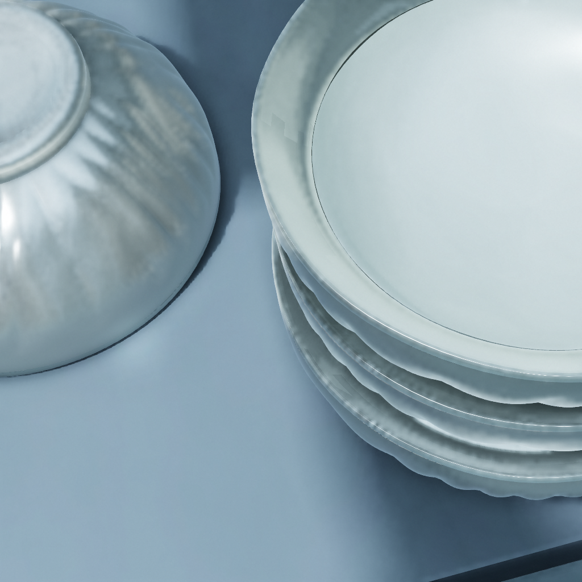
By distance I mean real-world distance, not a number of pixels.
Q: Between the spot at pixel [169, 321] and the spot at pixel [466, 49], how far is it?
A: 11.1 cm.
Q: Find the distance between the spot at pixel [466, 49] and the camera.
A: 30.4 cm.
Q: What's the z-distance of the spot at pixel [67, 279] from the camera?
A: 33.7 cm.
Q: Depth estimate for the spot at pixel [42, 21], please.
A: 34.9 cm.
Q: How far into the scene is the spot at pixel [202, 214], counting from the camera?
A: 36.2 cm.
